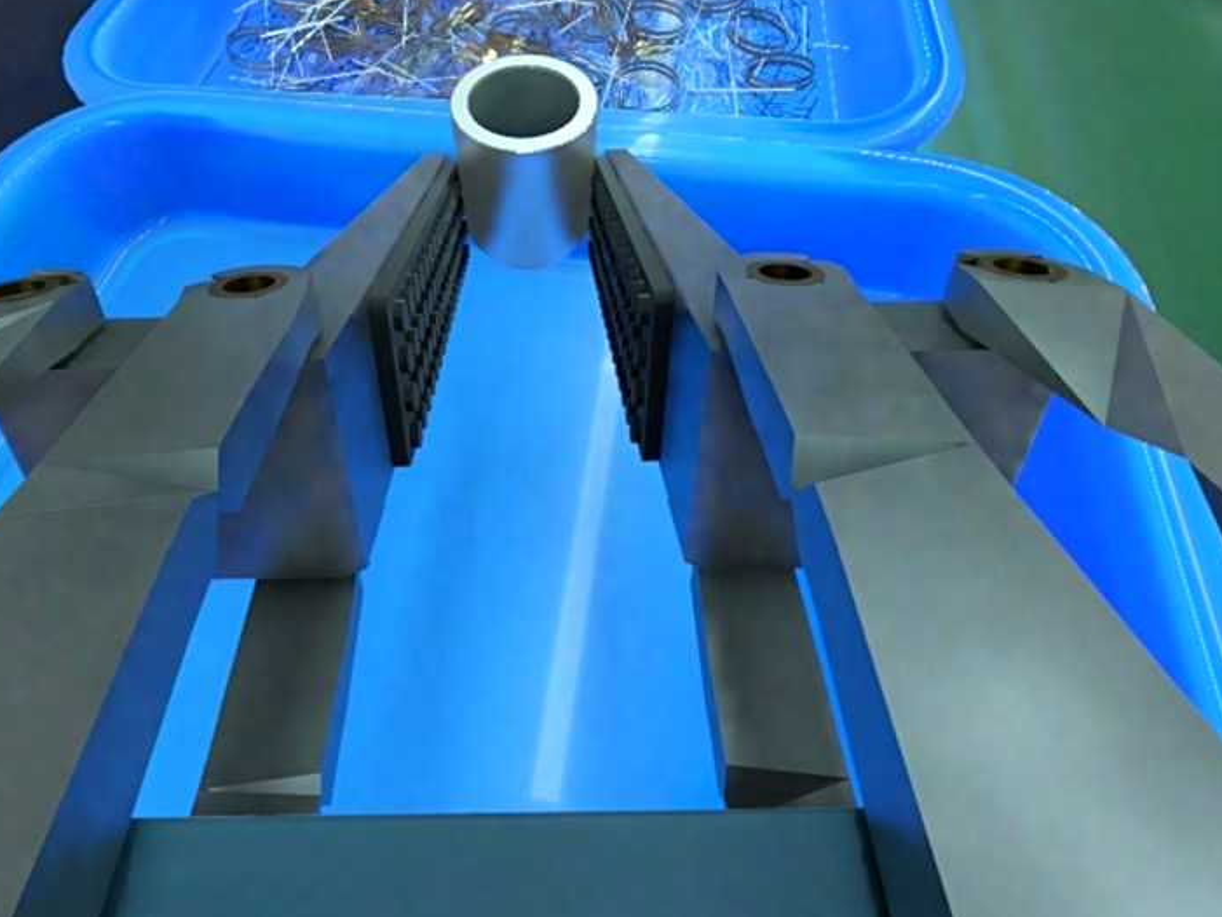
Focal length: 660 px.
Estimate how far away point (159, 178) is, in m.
0.210
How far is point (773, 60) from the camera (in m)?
0.259
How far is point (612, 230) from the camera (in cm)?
9.0
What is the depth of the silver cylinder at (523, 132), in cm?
11.4
